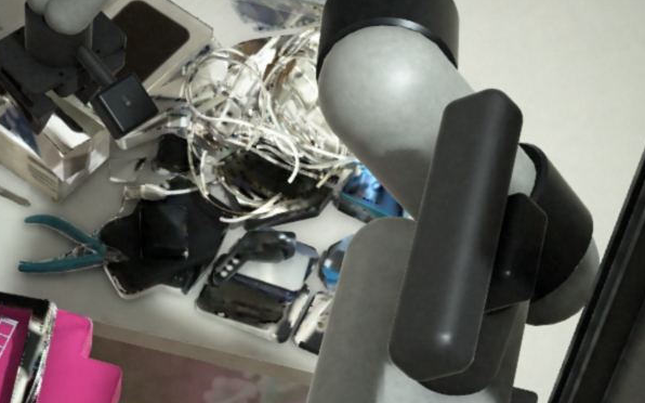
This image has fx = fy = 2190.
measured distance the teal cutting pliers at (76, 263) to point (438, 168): 0.84 m.
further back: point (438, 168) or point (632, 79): Point (632, 79).
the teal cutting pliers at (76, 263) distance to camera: 1.98 m.
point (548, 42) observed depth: 2.21 m.
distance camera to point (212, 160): 2.08 m.
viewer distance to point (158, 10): 2.05 m.
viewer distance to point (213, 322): 1.98 m.
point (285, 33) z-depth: 2.18 m.
